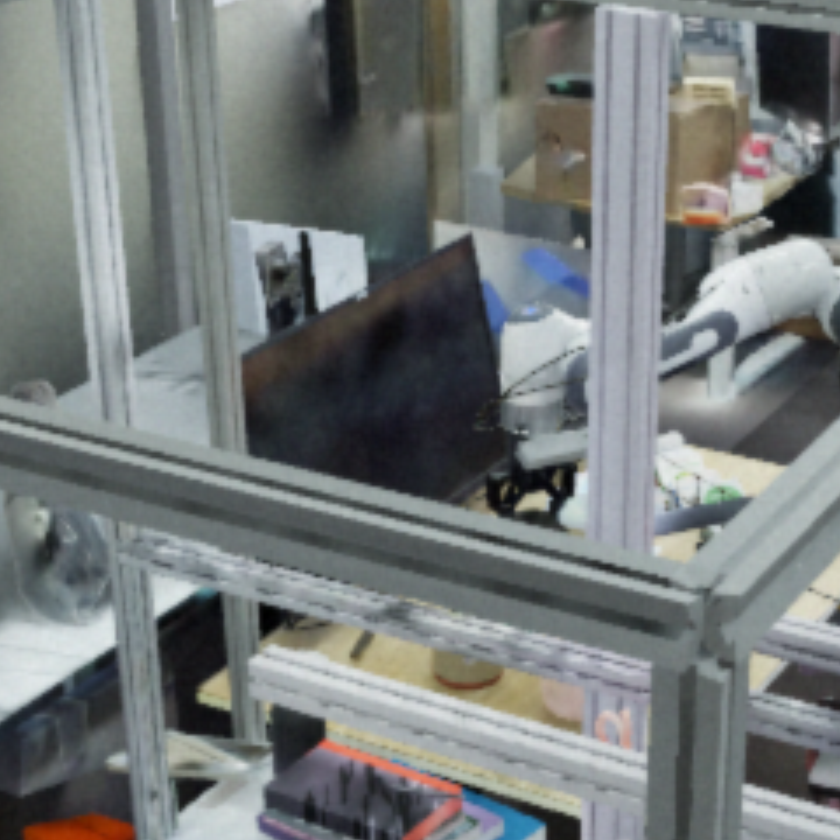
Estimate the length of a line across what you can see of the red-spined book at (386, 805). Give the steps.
True size: about 23.6 cm
Endpoints: (284, 770), (442, 825)
Apparent size = sqrt((442 - 284)^2 + (825 - 770)^2) = 167 px
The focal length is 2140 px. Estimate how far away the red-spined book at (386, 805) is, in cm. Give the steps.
Depth = focal length * true size / apparent size = 2140 * 23.6 / 167 = 302.4 cm
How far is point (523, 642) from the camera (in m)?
2.552
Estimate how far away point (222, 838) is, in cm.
304.1
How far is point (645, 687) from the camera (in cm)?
248.0
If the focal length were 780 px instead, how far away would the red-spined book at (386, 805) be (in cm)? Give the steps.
Depth = focal length * true size / apparent size = 780 * 23.6 / 167 = 110.2 cm
